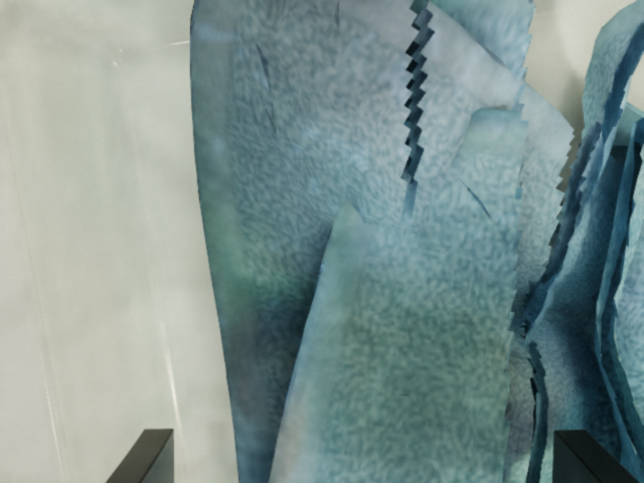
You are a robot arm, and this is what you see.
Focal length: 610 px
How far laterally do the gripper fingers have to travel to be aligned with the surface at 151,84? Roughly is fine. left 6 cm
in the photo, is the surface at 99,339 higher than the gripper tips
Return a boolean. true
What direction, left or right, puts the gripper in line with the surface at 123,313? left
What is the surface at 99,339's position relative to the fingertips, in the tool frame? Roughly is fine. left 8 cm, then up 2 cm, then forward 4 cm
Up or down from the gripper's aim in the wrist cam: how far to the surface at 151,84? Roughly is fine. up 10 cm
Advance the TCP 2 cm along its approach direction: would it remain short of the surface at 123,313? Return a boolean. true
